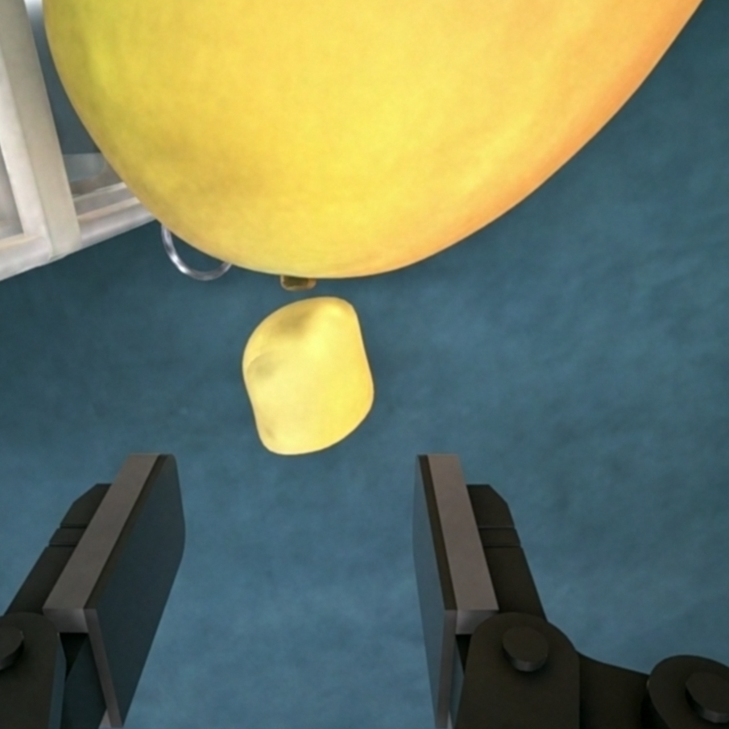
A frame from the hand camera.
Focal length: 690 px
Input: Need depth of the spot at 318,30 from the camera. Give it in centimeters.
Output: approx. 8.4 cm
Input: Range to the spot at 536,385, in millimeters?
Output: approx. 199 mm
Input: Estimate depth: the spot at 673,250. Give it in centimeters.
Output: approx. 18.0 cm
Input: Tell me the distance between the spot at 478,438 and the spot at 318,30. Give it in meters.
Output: approx. 0.144 m
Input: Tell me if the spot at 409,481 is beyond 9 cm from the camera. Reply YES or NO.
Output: YES
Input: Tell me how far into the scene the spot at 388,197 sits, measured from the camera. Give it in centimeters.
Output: approx. 9.8 cm
